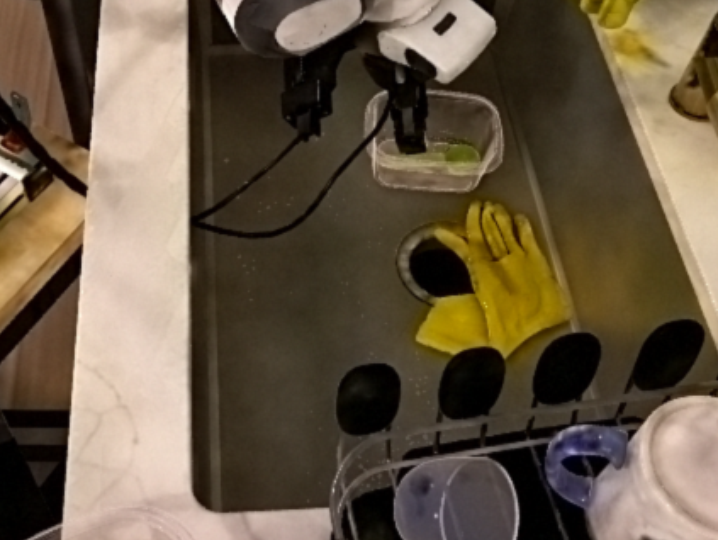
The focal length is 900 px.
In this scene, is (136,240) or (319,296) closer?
(136,240)

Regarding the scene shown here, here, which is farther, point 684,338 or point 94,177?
point 94,177

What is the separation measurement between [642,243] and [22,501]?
856 millimetres

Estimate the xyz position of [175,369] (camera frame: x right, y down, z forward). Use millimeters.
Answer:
(-133, 72, 641)

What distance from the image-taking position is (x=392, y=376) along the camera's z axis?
0.504 m

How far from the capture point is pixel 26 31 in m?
2.142

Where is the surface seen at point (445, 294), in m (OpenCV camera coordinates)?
(0.099, 0.029, 1.058)

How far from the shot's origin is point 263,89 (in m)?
1.138

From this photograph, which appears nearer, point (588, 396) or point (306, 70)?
point (306, 70)

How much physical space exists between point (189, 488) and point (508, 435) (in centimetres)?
22.1

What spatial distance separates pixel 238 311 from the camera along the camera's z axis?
94.5 cm

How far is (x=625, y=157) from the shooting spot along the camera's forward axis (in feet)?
2.845

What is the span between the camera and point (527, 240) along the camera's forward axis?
1.036 meters

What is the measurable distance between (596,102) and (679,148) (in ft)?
0.431

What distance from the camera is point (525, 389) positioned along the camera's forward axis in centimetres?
93.5

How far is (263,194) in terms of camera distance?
104.1 cm

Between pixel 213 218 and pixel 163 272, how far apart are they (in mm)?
329
